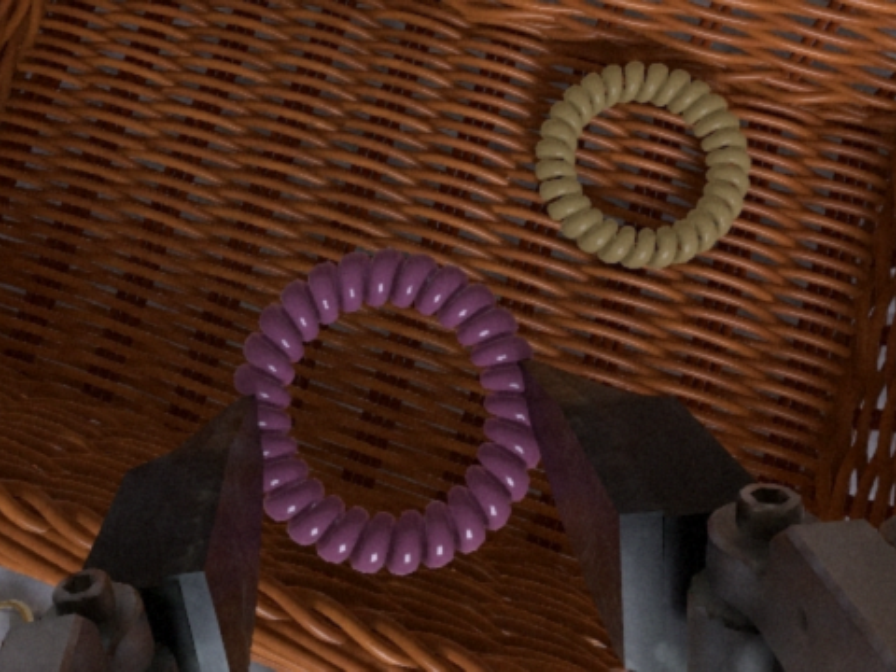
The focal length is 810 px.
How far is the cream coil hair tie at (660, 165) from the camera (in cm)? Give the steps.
Physical size ≈ 5.3 cm
Edge pixels: (535, 165), (750, 165)
Apparent size = 750 - 535 = 215 px
Distance = focal length · physical size / apparent size = 810 · 5.3 / 215 = 20.0 cm
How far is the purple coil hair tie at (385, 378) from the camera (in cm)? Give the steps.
Physical size ≈ 5.4 cm
Edge pixels: (356, 252), (430, 567)
Apparent size = √((430 - 356)² + (567 - 252)²) = 324 px
Distance = focal length · physical size / apparent size = 810 · 5.4 / 324 = 13.5 cm
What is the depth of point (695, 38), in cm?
21.4
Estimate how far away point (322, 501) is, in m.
0.134
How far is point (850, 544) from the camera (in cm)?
5.7
